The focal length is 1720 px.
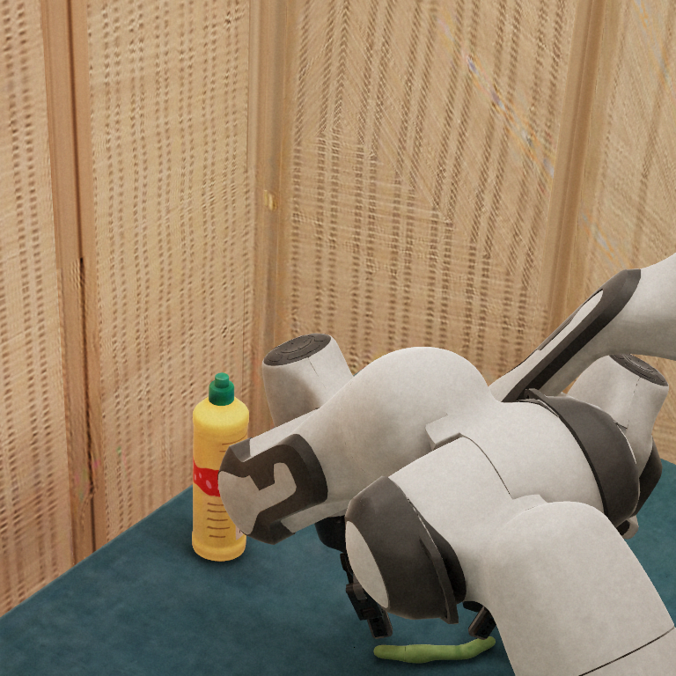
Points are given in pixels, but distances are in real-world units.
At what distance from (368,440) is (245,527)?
315 mm

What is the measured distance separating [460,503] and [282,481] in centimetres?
29.7

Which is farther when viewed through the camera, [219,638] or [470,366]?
[219,638]

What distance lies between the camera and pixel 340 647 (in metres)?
1.859

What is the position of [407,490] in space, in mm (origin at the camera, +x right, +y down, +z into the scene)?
(49, 106, 1198)

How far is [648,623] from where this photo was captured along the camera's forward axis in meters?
1.106

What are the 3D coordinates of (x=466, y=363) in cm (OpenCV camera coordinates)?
(9.5, 1.9, 128.4)

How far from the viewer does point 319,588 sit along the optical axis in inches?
76.49

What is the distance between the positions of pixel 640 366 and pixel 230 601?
1.805ft

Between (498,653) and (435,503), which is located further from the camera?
(498,653)

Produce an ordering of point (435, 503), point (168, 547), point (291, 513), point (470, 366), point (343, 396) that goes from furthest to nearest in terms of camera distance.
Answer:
point (168, 547) → point (291, 513) → point (343, 396) → point (470, 366) → point (435, 503)

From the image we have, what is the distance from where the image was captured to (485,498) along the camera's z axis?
118.5cm

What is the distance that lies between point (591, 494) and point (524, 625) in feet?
0.436

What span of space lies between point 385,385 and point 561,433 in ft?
0.457

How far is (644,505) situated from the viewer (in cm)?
210.9

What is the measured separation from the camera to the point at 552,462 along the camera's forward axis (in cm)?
120.1

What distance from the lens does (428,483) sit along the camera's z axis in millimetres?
1197

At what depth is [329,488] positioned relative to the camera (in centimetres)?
140.6

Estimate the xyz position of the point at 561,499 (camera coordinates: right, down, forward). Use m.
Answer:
(0.155, 0.112, 1.197)

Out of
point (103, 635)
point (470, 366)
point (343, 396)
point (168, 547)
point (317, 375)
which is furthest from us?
point (168, 547)

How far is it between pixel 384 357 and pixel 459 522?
19.2cm

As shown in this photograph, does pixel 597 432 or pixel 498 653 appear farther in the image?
pixel 498 653

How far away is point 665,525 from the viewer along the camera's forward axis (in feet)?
6.809
